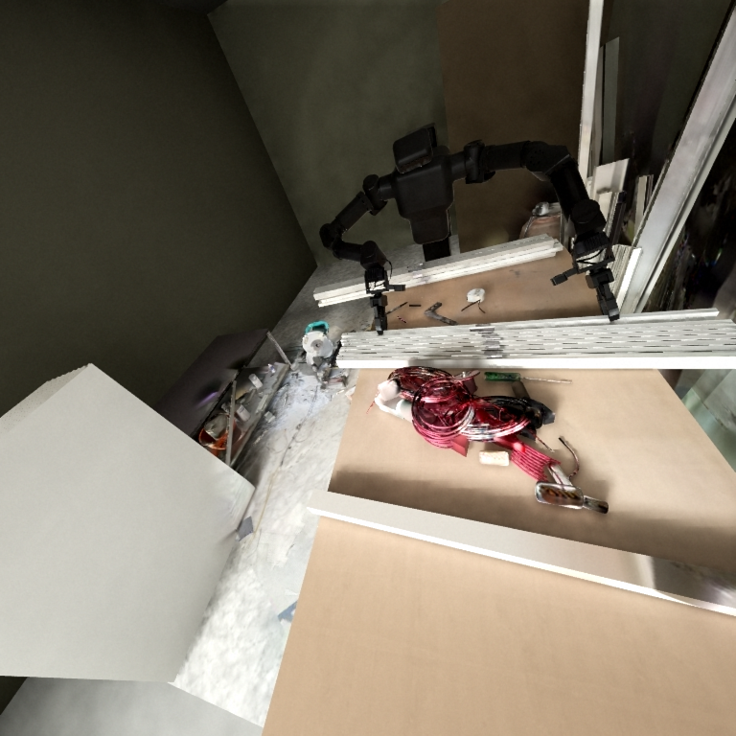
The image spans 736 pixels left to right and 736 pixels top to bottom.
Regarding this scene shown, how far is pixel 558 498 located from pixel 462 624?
1.089 feet

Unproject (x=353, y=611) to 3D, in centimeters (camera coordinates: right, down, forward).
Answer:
(-3.3, 54.8, 64.6)

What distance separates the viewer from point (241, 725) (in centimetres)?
126.0

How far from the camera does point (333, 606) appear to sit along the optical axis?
0.665 metres

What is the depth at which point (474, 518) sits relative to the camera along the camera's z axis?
704 mm

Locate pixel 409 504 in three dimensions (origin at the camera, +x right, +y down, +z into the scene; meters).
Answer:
(0.112, 0.368, 0.776)

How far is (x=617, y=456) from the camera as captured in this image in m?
0.707

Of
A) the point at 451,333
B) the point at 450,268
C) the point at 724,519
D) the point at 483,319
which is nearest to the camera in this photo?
the point at 724,519

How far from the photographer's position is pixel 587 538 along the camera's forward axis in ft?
2.013

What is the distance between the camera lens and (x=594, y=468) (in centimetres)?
70.4

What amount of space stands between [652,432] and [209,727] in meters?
2.109

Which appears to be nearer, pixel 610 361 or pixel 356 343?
pixel 610 361

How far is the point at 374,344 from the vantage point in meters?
1.269

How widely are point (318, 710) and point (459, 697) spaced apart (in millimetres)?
271

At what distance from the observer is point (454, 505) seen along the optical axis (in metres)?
0.740

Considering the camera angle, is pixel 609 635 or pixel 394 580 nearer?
pixel 609 635

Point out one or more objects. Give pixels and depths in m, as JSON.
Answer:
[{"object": "white profile", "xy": [510, 360], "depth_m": 0.980}]

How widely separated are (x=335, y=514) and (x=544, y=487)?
0.521m
